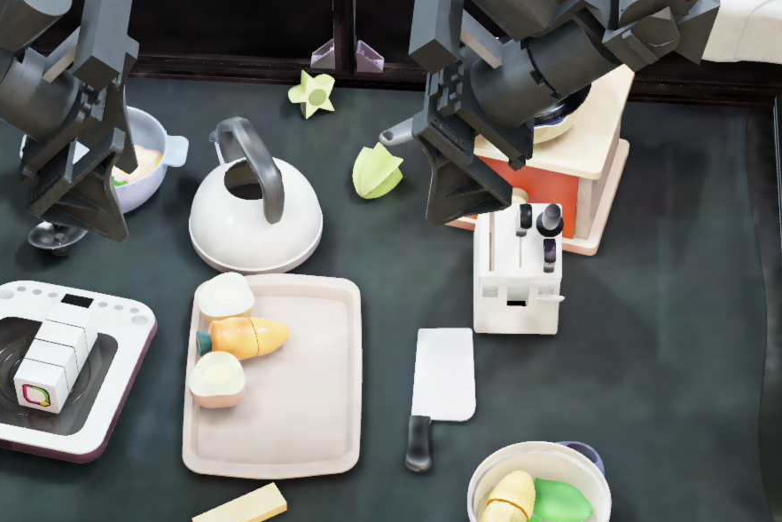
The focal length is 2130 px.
**Question:** How much distance separates the camera from the halved toy food @ (x=210, y=378)? A rough figure will do.
**Answer:** 1.8 meters

**Question:** Across, is the halved toy food @ (x=210, y=378) bigger than 0.03 meters?
**Answer:** yep

**Question:** In three-dimensional space, how far apart are the toy kettle @ (x=273, y=208) and the toy cleaver @ (x=455, y=373)? A rough figure will do.
**Answer:** 0.2 meters

